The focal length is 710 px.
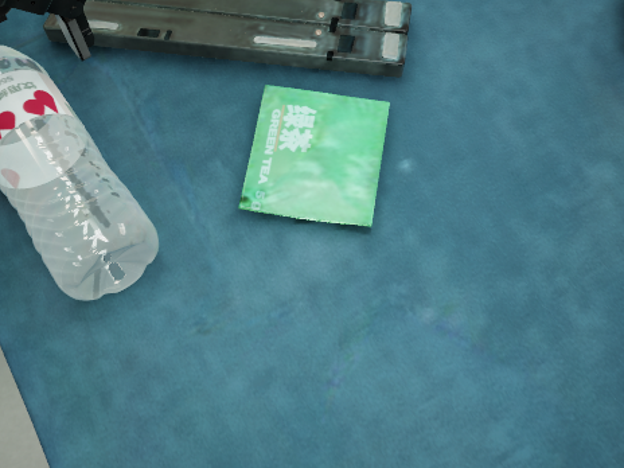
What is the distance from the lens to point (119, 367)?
1.365ft

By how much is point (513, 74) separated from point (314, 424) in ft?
0.924

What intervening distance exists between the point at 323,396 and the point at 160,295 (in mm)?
117

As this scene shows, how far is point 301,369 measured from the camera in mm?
417

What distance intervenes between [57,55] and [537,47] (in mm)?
349

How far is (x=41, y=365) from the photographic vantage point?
16.38 inches

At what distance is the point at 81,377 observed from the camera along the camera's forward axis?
413mm

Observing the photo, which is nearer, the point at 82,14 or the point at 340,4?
the point at 82,14

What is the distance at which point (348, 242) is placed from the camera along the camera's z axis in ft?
1.485

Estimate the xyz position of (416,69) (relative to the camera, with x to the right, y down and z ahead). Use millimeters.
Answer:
(74, -117, 512)

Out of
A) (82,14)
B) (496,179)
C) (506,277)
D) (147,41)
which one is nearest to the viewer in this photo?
(82,14)

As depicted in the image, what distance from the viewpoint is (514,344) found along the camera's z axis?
0.425 m

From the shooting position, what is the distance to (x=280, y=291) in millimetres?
438

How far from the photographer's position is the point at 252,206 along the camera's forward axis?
1.493 feet

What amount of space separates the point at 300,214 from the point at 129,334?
0.129 m

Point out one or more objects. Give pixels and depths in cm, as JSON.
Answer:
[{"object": "green flat packet", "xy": [338, 176], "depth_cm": 46.1}, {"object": "clear water bottle", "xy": [61, 209], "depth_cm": 39.0}]

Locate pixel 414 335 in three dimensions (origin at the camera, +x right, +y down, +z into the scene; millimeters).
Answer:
(61, 60, 427)

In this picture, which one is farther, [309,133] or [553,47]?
[553,47]
